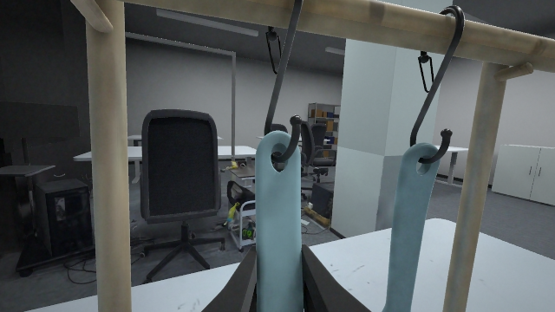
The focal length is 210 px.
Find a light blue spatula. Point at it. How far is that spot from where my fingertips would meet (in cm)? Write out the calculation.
Where the fingertips would meet: at (279, 255), depth ≈ 10.2 cm
Light blue spatula: at (277, 221), depth ≈ 9.5 cm
Ahead = object depth - fingertip depth = 9.5 - 10.2 = -0.7 cm
Right of the fingertips ≈ -0.1 cm
Down from the fingertips ≈ -1.9 cm
Distance = √(ahead² + right² + down²) = √((-0.7)² + (-0.1)² + (-1.9)²) = 2.0 cm
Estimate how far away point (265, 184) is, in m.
0.098
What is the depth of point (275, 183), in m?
0.099
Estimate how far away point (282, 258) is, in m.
0.090
